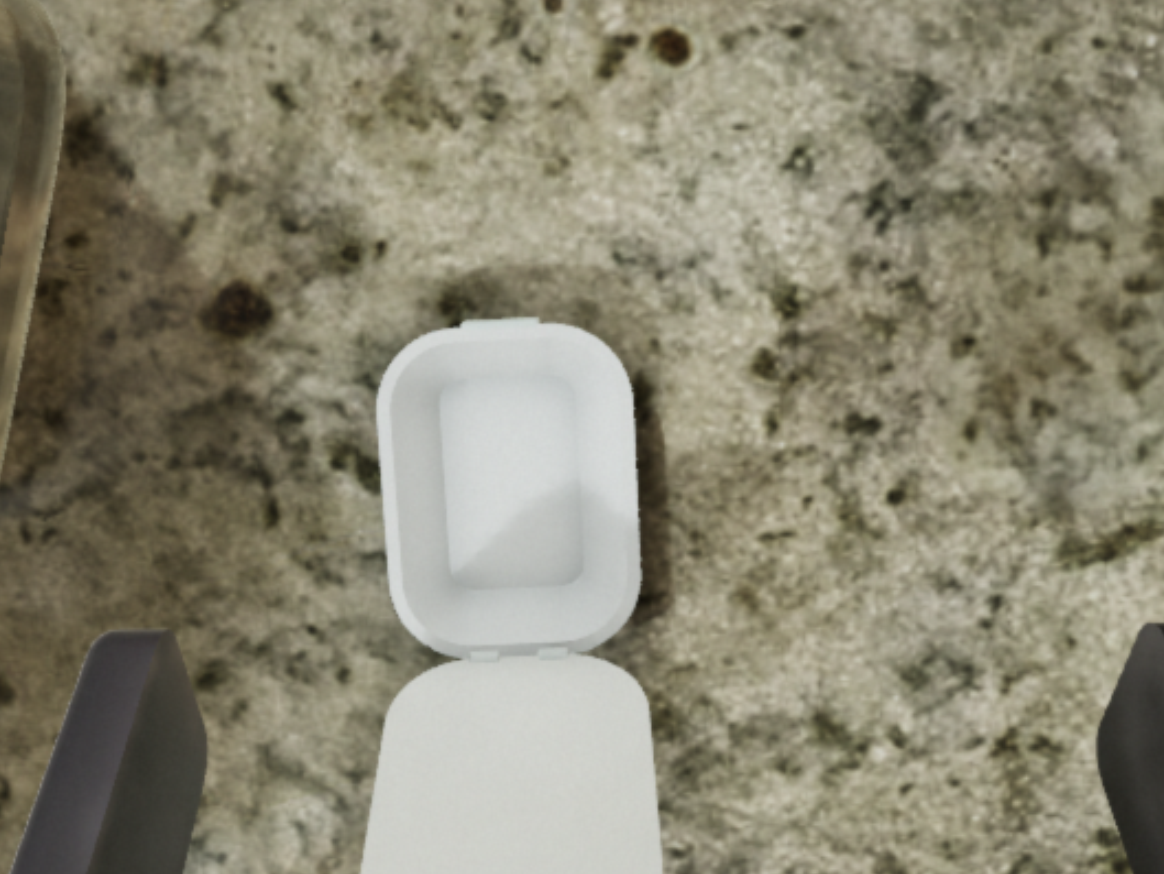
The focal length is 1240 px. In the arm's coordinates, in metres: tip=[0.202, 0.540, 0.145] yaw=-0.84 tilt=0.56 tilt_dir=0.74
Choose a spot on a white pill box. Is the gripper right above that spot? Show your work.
White pill box: pixel (524, 762)
Spot straight below the gripper: (624, 414)
Gap right in the image ≈ -0.018 m
Gap up in the image ≈ -0.054 m
Image right, in the arm's axes = (cos(yaw), sin(yaw)) = (cos(-0.84), sin(-0.84)) = (0.667, -0.745)
Image up, in the arm's axes = (-sin(yaw), cos(yaw)) = (0.745, 0.667)
Move = gap right × image right + gap up × image up = -0.018 × (0.667, -0.745) + (-0.054) × (0.745, 0.667) = (-0.052, -0.023) m
Goal = tip + move = (0.202, 0.540) + (-0.052, -0.023) = (0.150, 0.517) m
Distance to move = √((-0.052)² + (-0.023)²) = 0.057 m
Lined up (within 0.02 m)? 0.057 ≥ 0.02, so no
